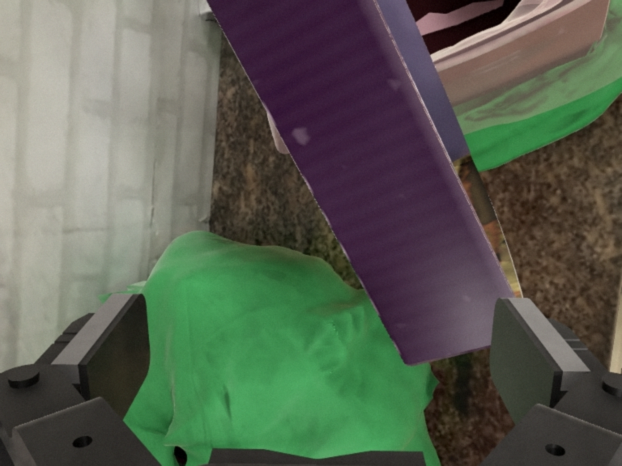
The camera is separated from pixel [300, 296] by 57 cm.
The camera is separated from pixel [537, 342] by 12 cm.
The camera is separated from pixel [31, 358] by 58 cm.
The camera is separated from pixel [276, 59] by 20 cm.
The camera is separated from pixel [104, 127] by 63 cm.
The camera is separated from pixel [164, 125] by 72 cm.
